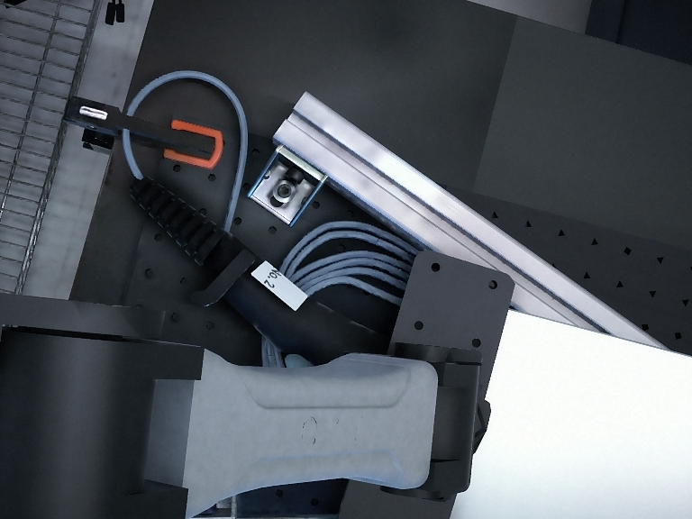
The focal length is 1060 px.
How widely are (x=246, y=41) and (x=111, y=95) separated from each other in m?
0.786

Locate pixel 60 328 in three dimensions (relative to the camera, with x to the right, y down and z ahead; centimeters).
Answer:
(-9.2, 2.2, 34.2)

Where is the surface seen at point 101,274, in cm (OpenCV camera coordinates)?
(-17.4, 1.1, 75.7)

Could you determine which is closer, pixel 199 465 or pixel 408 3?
pixel 199 465

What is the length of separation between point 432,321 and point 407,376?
0.175m

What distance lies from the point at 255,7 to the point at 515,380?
0.327 meters

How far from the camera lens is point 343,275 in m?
0.739

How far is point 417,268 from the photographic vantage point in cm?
70.2

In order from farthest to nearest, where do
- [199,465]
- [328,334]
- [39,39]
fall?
1. [39,39]
2. [328,334]
3. [199,465]

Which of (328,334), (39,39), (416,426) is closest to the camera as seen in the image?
(416,426)

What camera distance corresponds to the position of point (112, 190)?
761 mm

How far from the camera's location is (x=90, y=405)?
344mm

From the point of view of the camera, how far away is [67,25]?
1514 millimetres

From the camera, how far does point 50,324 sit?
34.1 cm

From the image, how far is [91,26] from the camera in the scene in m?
1.388

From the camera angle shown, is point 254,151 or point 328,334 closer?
point 328,334

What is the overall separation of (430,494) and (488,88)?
336mm

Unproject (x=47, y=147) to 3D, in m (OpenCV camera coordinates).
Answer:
(-0.422, -0.158, 1.502)

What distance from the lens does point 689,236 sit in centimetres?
79.4

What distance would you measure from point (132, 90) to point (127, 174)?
6.1cm

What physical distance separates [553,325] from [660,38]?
0.766 metres

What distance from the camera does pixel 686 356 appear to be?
0.732m

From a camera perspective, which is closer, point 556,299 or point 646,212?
point 556,299
